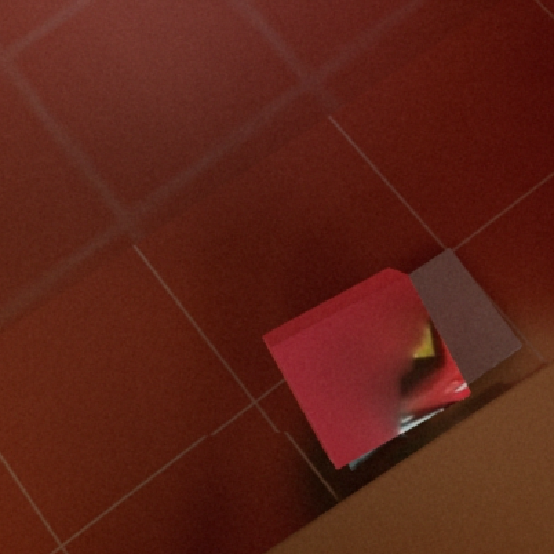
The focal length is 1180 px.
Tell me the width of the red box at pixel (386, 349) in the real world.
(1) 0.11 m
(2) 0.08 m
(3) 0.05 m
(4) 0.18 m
4
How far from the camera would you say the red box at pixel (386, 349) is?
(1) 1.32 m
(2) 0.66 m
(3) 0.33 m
1
